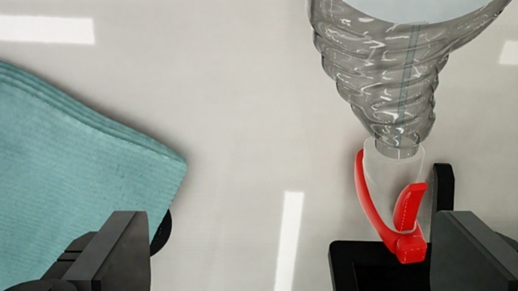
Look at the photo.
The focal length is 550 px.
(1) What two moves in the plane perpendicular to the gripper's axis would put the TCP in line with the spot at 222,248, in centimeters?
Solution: left 3.6; down 12.3
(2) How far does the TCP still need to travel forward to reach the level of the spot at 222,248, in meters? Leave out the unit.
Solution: 0.282
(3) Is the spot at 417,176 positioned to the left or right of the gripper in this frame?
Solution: right
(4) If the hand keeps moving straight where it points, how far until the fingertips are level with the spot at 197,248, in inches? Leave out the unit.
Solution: 11.1
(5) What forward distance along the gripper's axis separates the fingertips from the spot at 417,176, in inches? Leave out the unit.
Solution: 7.8
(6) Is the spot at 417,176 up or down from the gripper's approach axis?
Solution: down
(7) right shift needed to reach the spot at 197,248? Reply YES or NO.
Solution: NO
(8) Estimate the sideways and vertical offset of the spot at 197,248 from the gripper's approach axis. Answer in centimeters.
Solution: left 5.5; down 12.3
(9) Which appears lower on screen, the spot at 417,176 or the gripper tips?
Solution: the gripper tips
